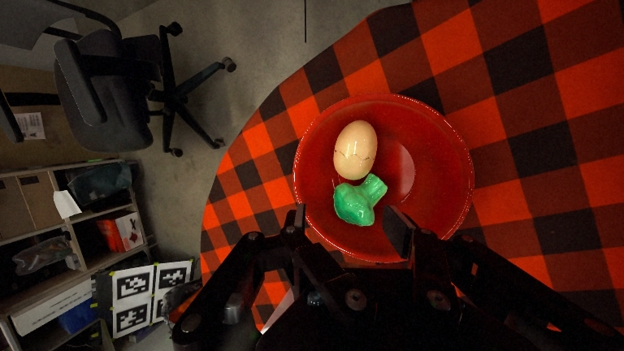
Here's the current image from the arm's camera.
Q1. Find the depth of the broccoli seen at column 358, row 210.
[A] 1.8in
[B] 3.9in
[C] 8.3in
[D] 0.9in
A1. C

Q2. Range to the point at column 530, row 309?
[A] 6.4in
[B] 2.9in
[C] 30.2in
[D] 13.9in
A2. B

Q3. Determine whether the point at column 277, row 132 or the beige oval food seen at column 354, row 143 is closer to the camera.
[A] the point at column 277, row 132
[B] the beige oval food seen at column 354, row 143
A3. B

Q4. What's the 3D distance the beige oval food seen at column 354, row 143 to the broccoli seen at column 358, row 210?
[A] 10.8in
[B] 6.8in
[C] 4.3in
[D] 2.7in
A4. D

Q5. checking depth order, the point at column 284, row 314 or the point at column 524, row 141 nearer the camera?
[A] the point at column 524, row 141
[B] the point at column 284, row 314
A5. B

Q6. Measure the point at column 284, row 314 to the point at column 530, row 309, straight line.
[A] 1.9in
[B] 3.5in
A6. B

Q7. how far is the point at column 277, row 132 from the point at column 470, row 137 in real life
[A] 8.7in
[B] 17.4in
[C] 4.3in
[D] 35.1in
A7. A

